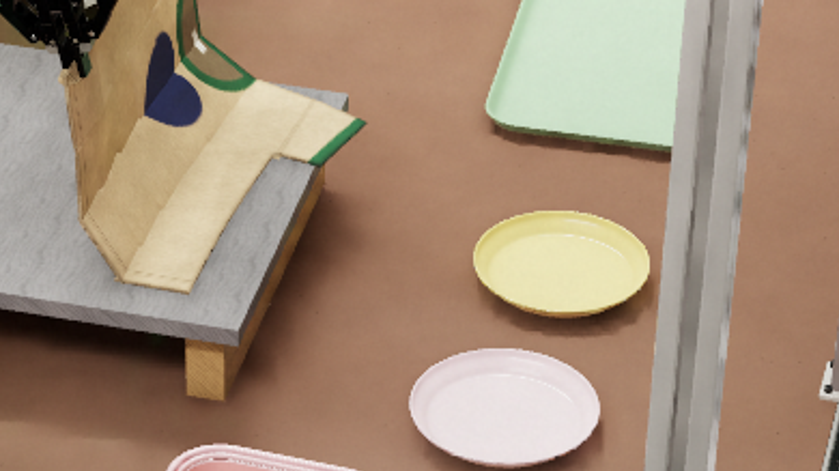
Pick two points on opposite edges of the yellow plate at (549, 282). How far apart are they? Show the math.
Actual size ≈ 18.6 cm
Opposite edges: (473, 264), (649, 264)
Apparent size = 649 - 473 = 176 px
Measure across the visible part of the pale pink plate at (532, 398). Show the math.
Actual size ≈ 18.9 cm
Opposite edges: (411, 407), (600, 407)
Apparent size = 600 - 411 = 189 px
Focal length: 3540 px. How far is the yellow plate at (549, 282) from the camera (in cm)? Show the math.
Distance = focal length × actual size / apparent size = 3540 × 18.6 / 176 = 374.1 cm
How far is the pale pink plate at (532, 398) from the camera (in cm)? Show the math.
Distance = focal length × actual size / apparent size = 3540 × 18.9 / 189 = 354.0 cm
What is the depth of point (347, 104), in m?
3.85
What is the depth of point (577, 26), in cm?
415.2
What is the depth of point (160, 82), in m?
3.73
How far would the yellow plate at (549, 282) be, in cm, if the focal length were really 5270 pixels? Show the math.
Distance = focal length × actual size / apparent size = 5270 × 18.6 / 176 = 556.9 cm
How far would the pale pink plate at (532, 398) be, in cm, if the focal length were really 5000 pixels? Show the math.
Distance = focal length × actual size / apparent size = 5000 × 18.9 / 189 = 500.0 cm
